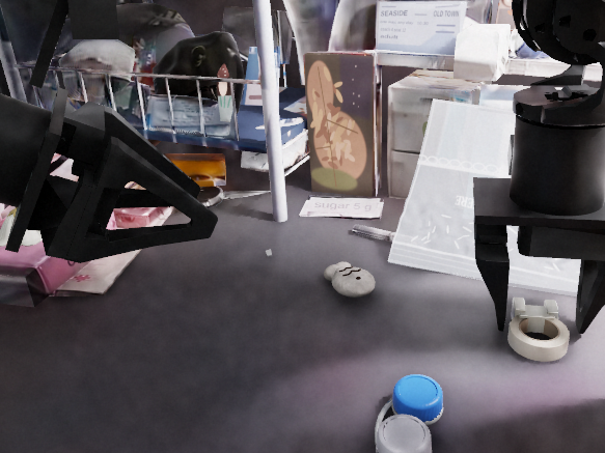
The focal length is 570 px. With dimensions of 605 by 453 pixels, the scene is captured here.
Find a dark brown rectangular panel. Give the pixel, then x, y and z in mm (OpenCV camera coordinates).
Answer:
[355, 164], at (58, -68, 610)

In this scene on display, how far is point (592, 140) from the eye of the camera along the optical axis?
1.017 ft

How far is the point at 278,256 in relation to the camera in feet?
1.704

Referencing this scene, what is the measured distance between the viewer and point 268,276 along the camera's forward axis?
491 millimetres

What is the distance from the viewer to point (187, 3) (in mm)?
839

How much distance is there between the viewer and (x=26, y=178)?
301 millimetres

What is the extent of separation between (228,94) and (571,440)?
0.411 meters

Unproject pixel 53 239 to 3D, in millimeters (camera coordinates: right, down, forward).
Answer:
(-126, 7, 297)

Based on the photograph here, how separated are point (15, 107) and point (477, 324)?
32.6 centimetres

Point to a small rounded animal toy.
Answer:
(358, 281)

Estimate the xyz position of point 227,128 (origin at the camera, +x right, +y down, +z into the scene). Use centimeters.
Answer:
(-7.5, -9.9, 57.2)

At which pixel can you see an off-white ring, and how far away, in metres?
[518,324], 0.386 metres

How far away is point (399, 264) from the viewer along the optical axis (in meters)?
0.491

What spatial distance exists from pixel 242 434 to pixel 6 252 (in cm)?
28.3

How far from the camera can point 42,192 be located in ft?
1.095

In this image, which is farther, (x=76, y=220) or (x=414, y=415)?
(x=414, y=415)

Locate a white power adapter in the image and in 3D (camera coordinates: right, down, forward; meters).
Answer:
(477, 51), at (0.150, -0.150, 0.472)

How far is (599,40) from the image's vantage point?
276 mm

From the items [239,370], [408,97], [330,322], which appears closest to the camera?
[239,370]

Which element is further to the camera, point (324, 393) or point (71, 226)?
point (324, 393)

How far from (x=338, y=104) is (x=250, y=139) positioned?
0.329ft
